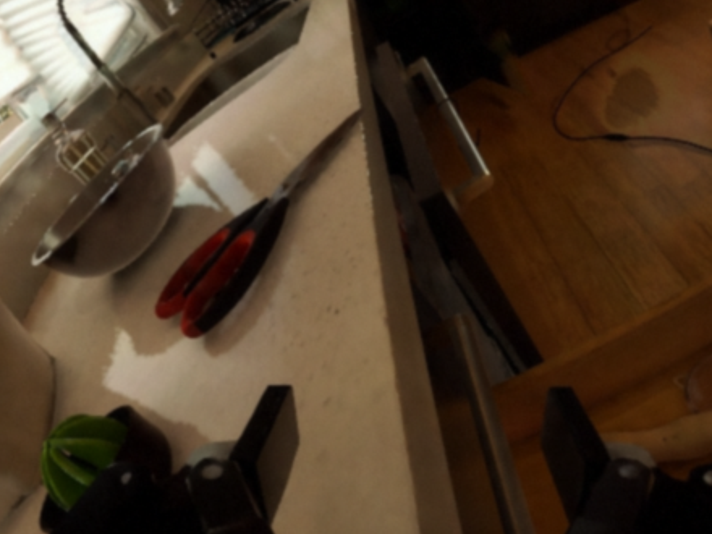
Need depth of the scissors @ x=198, y=283 from the camera. Give it in mm. Format: JSON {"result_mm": 315}
Estimate the distance from the camera to the silver bowl @ x=115, y=216. Give it in mm. Format: JSON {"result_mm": 420}
So is pixel x=641, y=350 further from the camera than 700 mm, would you say? Format: JSON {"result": false}
If I'm looking through this camera, how far away is pixel x=222, y=432, in mm? Format: JSON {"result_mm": 230}
What's the camera depth reading for pixel x=311, y=340, in mm? Format: JSON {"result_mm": 237}
Work out how far pixel x=504, y=230 is from the camera's viewpoint. Give it in mm. Format: JSON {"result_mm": 1583}
Which is nearer to the camera, would you say: pixel x=114, y=253 or pixel x=356, y=127? Format: JSON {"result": "pixel x=356, y=127"}
